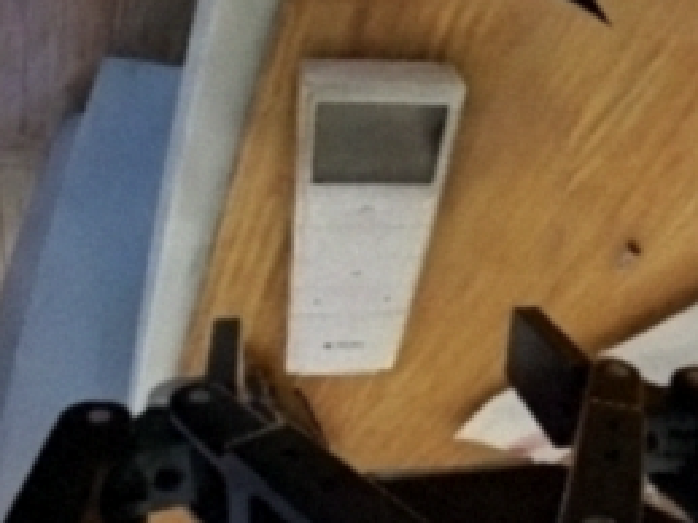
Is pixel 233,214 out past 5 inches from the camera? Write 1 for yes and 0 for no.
1
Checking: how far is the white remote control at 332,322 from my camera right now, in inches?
Depth: 8.8 inches.
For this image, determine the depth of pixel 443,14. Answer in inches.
Looks like 6.3 inches.
